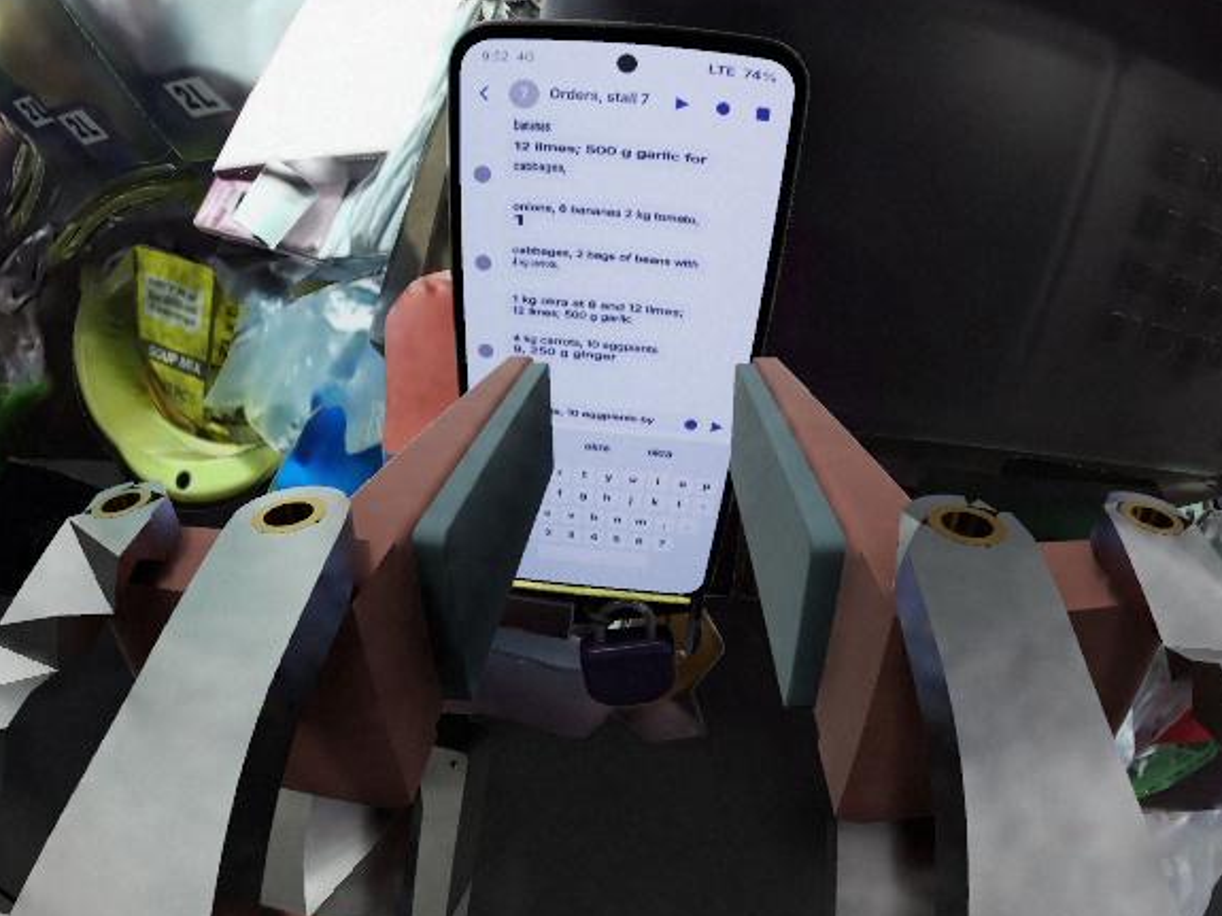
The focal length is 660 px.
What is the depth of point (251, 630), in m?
0.031
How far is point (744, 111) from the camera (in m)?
0.120
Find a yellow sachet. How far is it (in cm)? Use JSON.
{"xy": [166, 309], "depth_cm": 36.8}
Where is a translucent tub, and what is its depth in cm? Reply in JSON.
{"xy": [66, 66], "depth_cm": 23.5}
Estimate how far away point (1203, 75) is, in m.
0.100
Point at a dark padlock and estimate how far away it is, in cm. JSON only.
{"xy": [619, 662], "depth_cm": 21.4}
